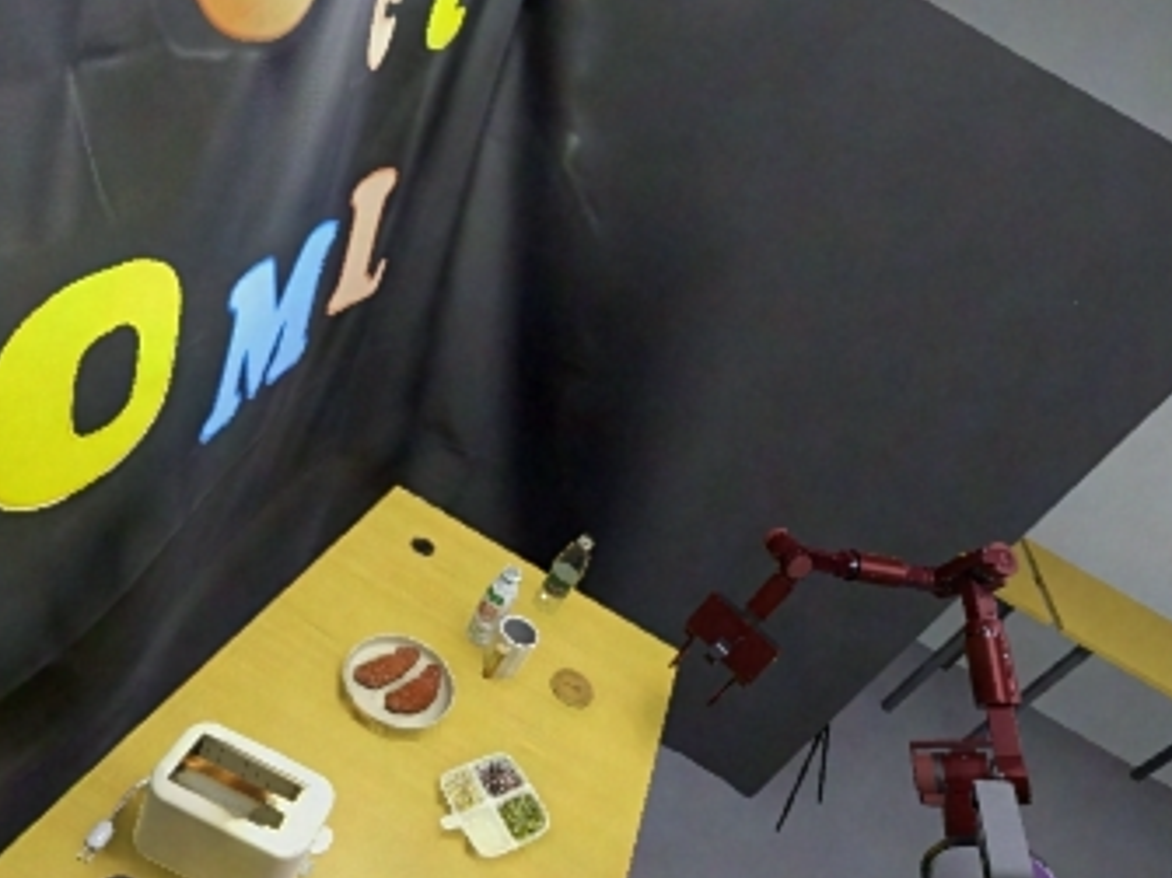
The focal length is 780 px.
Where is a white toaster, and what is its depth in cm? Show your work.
Location: (267, 865)
Edge pixels: (150, 774), (307, 853)
Apparent span = sqrt((307 - 150)^2 + (853 - 774)^2) = 176 px
Real span: about 22.2 cm
Depth = focal length * real span / apparent span = 780 * 22.2 / 176 = 98.4 cm
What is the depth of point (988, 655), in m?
1.381
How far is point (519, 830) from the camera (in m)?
1.333
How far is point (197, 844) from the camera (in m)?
1.011
